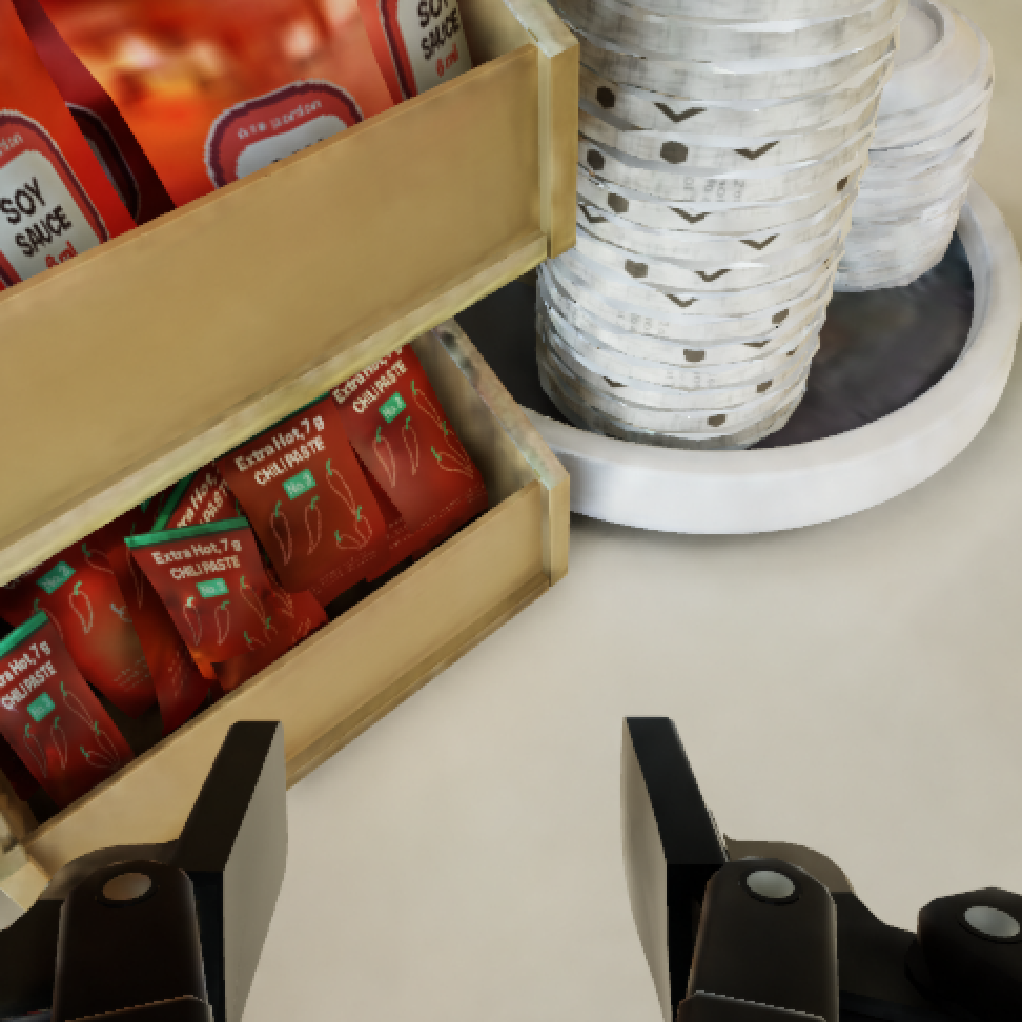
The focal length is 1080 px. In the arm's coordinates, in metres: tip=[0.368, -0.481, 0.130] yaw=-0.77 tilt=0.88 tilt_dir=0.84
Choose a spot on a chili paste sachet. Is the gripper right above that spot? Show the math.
Chili paste sachet: pixel (74, 726)
Where the gripper would land: (489, 1020)
Error right in the picture ≈ -0.089 m
Error up in the picture ≈ 0.046 m
Picture right, in the arm's axes = (cos(yaw), sin(yaw)) = (cos(-0.77), sin(-0.77)) = (0.718, -0.696)
Picture up, in the arm's axes = (-sin(yaw), cos(yaw)) = (0.696, 0.718)
Move = error right × picture right + error up × picture up = -0.089 × (0.718, -0.696) + 0.046 × (0.696, 0.718) = (-0.032, 0.095) m
Goal = tip + move = (0.368, -0.481) + (-0.032, 0.095) = (0.336, -0.386) m
Length of the move = √((-0.032)² + 0.095²) = 0.100 m
Lined up (within 0.02 m)? 0.100 ≥ 0.02, so no
